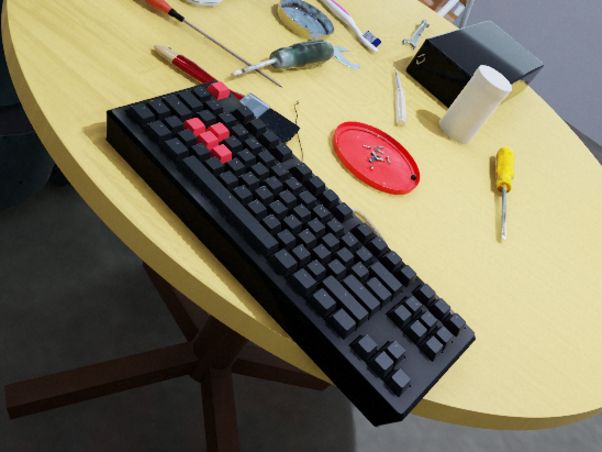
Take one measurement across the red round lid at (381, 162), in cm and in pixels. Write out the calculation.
Actual size ≈ 12.1 cm
Edge pixels: (336, 128), (415, 188)
Size in pixels = √((415 − 336)² + (188 − 128)²) = 99 px
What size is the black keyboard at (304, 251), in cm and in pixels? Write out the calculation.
Actual size ≈ 36.3 cm
Edge pixels: (159, 95), (432, 387)
Size in pixels = √((432 − 159)² + (387 − 95)²) = 400 px
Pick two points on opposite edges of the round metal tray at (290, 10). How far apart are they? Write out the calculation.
Actual size ≈ 8.7 cm
Edge pixels: (280, 4), (331, 35)
Size in pixels = √((331 − 280)² + (35 − 4)²) = 60 px
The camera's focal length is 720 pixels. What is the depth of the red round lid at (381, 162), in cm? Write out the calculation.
Distance from the camera = focal length × actual size / size in pixels = 720 × 12.1 / 99 = 88.0 cm
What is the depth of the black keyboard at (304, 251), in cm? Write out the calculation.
Distance from the camera = focal length × actual size / size in pixels = 720 × 36.3 / 400 = 65.3 cm
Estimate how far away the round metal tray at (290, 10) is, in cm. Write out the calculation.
Distance from the camera = focal length × actual size / size in pixels = 720 × 8.7 / 60 = 104.4 cm
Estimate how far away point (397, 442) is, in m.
1.59
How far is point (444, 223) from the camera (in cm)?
85.6
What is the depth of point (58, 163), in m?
0.64
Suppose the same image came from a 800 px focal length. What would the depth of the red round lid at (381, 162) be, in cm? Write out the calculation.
Distance from the camera = focal length × actual size / size in pixels = 800 × 12.1 / 99 = 97.8 cm
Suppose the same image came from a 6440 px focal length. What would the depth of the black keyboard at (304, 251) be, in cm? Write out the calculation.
Distance from the camera = focal length × actual size / size in pixels = 6440 × 36.3 / 400 = 584.4 cm
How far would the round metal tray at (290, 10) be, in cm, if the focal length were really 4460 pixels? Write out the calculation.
Distance from the camera = focal length × actual size / size in pixels = 4460 × 8.7 / 60 = 646.7 cm
